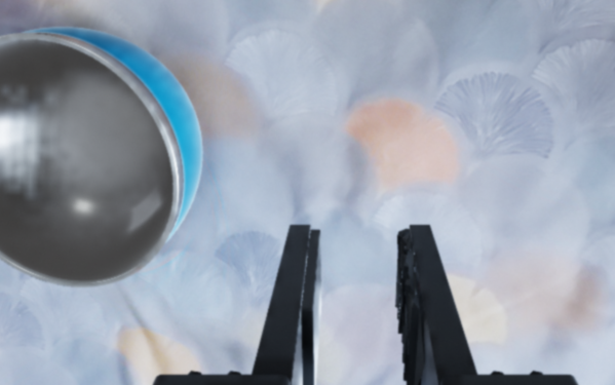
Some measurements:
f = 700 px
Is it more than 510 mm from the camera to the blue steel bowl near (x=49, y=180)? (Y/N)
N
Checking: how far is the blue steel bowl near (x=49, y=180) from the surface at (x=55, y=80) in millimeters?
55 mm
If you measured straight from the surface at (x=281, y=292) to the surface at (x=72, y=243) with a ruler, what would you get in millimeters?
223 mm
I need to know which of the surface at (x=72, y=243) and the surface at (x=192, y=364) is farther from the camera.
the surface at (x=192, y=364)
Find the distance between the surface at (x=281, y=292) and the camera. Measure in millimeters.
181 mm
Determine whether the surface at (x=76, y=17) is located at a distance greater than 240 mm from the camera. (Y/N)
Y
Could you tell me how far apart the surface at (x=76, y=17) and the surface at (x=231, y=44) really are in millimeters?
85 mm
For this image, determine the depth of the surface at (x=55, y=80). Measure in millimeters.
365 mm
